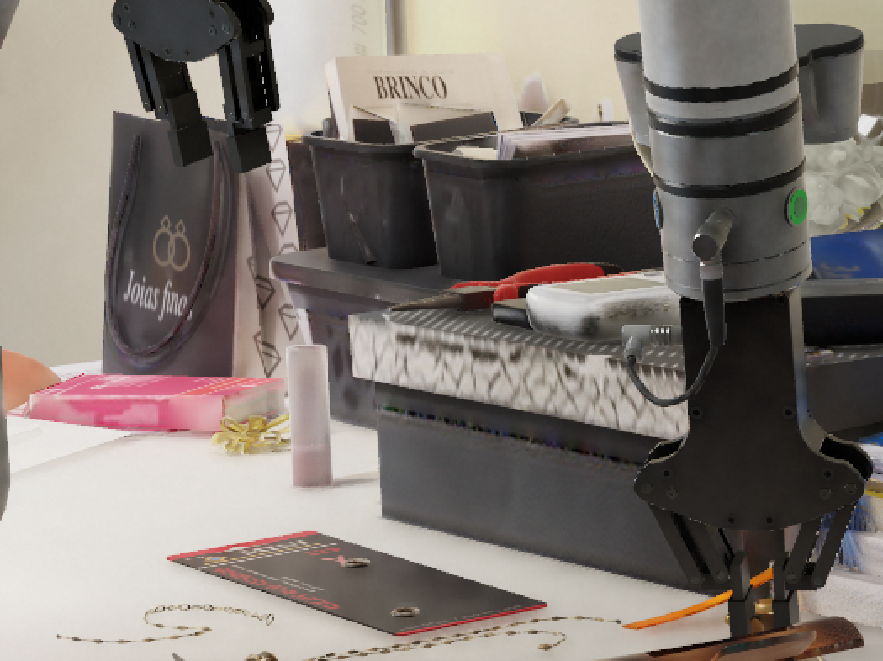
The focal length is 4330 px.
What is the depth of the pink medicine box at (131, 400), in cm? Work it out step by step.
Actual size ≈ 13.1 cm
Endpoints: (28, 398), (285, 405)
Apparent size = √((285 - 28)² + (405 - 398)²) = 257 px
Distance = focal length · actual size / apparent size = 4330 · 13.1 / 257 = 220.7 cm
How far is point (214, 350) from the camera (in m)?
2.242
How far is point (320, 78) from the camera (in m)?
2.283
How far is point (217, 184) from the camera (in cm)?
221.5
